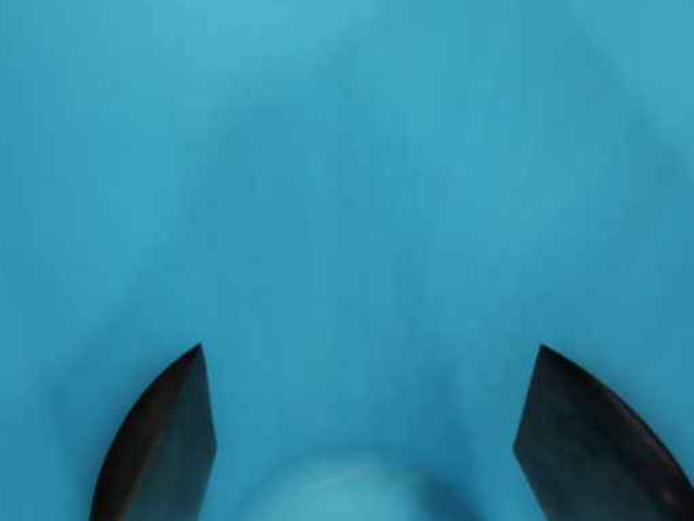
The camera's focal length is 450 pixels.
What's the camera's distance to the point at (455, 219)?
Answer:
I'd say 67 millimetres.
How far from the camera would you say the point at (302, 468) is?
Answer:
94 millimetres.
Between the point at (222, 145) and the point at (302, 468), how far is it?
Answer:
Roughly 71 millimetres in a straight line.
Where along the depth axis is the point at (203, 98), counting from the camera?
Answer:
It's about 52 millimetres away.
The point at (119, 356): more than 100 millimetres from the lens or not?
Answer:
no
